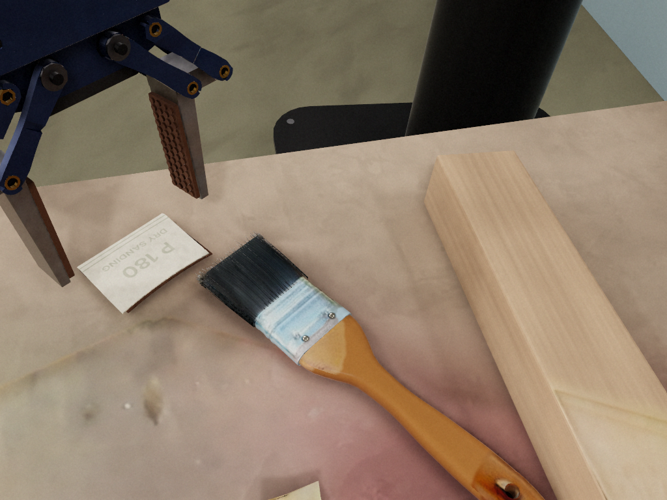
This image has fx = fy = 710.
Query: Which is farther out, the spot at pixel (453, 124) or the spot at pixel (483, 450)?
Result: spot at pixel (453, 124)
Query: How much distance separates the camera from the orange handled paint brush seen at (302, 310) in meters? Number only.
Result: 0.343
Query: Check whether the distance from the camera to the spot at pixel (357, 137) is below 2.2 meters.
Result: Yes
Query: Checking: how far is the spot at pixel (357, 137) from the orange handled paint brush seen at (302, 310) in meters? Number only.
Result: 0.830
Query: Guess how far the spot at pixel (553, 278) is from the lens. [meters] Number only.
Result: 0.336
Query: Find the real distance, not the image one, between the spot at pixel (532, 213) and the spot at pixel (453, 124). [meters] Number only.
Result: 0.533
